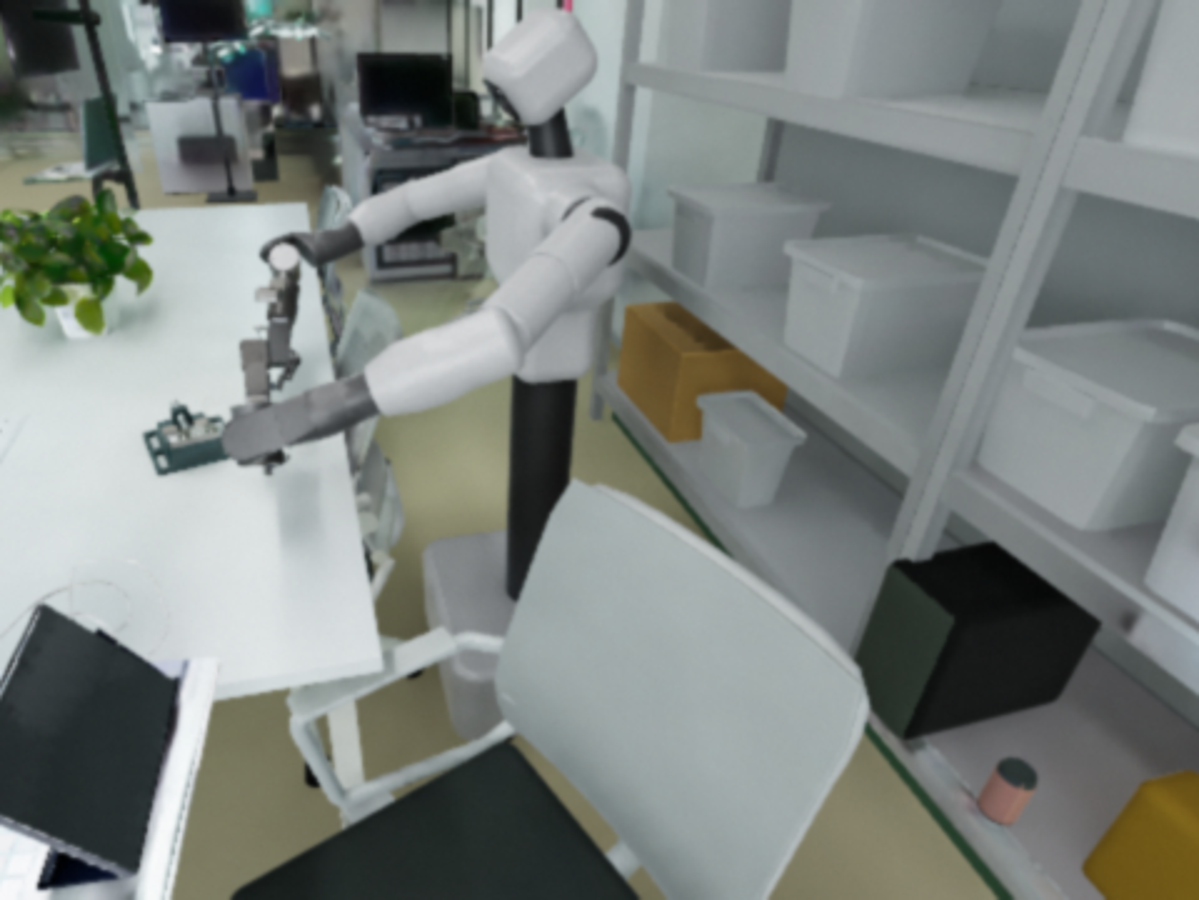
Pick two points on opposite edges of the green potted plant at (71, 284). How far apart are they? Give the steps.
Actual size ≈ 29.0 cm
Edges: (56, 205), (82, 337)
Apparent size = √((82 − 56)² + (337 − 205)²) = 135 px
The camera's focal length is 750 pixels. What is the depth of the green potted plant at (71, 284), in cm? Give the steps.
Distance = focal length × actual size / apparent size = 750 × 29.0 / 135 = 161.1 cm
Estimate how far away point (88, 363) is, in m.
1.601
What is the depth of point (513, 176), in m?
1.191
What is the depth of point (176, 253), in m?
2.299
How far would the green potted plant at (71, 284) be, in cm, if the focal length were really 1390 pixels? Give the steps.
Distance = focal length × actual size / apparent size = 1390 × 29.0 / 135 = 298.6 cm
